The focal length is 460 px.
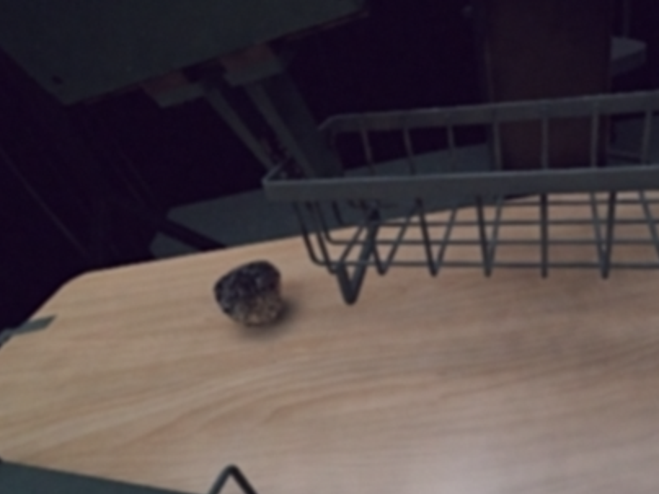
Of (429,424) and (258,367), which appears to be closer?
(429,424)

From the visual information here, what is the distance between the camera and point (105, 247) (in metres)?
1.611

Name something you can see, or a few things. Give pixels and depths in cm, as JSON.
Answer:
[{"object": "dark bristly scourer", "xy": [263, 294], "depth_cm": 44.0}]

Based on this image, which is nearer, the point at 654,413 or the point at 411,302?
the point at 654,413

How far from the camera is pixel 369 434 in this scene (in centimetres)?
32.4

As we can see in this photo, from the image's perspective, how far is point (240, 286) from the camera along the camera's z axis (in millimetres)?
437

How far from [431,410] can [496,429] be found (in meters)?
0.048

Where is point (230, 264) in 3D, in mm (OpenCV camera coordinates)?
(-103, 19, 581)

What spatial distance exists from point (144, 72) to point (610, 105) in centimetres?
21.9

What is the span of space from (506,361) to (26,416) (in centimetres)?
40.3

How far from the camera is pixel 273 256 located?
568 millimetres

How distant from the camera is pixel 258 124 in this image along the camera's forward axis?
23.7 cm

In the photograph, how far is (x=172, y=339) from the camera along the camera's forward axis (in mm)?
492

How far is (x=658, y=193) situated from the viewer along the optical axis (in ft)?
1.432

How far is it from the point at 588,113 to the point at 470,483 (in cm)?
22.6

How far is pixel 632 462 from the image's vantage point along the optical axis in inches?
9.49

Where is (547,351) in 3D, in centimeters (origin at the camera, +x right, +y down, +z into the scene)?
(16.8, 8.0, 32.5)
